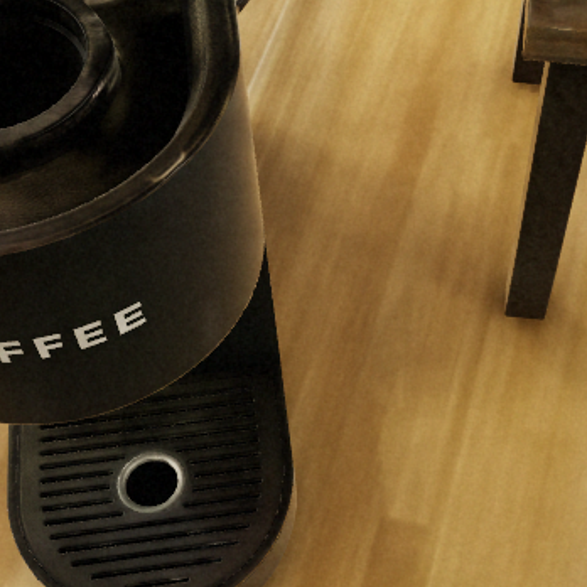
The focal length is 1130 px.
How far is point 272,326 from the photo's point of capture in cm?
48.3

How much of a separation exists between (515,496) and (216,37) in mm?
293

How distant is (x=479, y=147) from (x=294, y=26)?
0.458ft

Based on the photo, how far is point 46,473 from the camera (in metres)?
0.485

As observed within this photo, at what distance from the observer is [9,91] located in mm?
313

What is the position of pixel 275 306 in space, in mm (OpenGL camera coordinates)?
(-9, -6, -562)

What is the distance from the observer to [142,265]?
0.878ft

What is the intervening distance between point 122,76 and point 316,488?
26.6cm

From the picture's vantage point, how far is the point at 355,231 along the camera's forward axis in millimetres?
586

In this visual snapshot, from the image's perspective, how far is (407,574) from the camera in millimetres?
481

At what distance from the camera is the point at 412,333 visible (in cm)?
54.9

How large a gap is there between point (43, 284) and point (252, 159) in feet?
0.236

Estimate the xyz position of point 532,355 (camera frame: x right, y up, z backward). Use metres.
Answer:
(0.116, -0.030, -0.539)

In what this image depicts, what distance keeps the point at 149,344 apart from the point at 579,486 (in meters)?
0.275

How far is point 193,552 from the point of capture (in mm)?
461

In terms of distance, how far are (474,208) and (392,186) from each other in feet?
0.150

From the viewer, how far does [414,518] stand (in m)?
0.495

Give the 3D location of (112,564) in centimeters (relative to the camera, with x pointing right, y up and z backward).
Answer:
(-7.3, -11.0, -46.0)
